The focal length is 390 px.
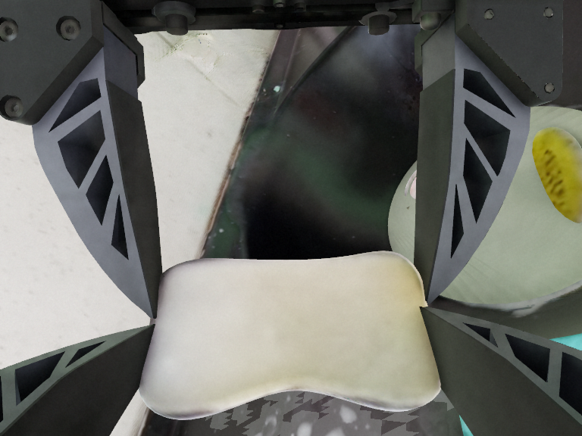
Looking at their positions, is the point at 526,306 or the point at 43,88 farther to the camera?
the point at 526,306

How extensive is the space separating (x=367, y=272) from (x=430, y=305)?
0.309m

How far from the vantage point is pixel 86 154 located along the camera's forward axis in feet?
0.399

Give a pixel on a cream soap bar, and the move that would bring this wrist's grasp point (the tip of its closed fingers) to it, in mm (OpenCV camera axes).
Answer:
(303,330), offset (5, -2, -5)

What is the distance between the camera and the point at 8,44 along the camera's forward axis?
98mm

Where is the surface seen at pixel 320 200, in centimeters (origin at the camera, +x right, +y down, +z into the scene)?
(3.9, -2.4, 52.2)

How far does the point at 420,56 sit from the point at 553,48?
4.2 centimetres

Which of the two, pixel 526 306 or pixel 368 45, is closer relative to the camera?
pixel 526 306

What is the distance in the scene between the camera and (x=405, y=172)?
541 millimetres

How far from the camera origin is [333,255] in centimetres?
47.2

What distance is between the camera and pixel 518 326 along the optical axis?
12.70 inches

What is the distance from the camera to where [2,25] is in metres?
0.098

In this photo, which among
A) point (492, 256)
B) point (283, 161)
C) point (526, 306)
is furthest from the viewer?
point (283, 161)

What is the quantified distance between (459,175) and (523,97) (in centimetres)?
2.6

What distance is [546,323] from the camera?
0.308m

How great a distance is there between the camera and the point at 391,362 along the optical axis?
11.0 cm

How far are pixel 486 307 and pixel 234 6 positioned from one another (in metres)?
0.361

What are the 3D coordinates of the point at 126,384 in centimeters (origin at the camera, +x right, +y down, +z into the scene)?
(-4.3, 4.3, 10.3)
